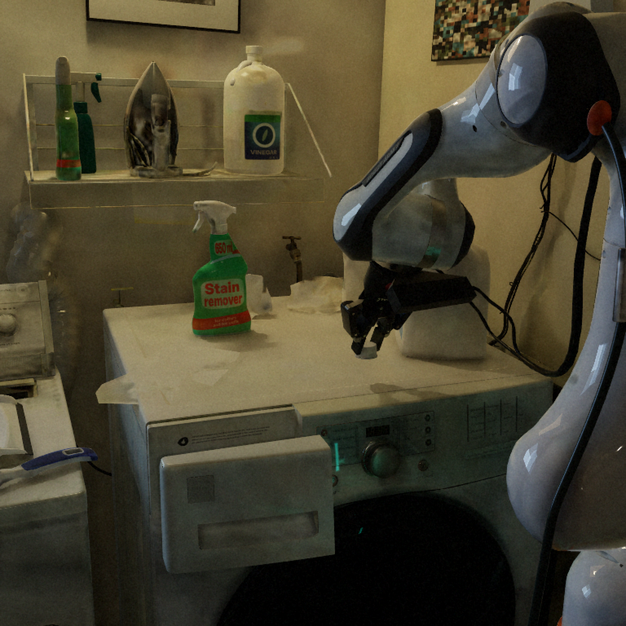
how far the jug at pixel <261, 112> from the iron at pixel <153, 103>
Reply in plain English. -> My estimate is 0.26 meters.
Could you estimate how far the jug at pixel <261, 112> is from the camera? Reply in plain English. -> Maybe 1.73 meters.
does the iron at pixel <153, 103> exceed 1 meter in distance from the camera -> yep
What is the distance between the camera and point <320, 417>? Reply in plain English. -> It's roughly 1.11 meters from the lens.
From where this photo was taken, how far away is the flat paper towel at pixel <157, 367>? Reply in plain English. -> Depth: 1.28 meters.
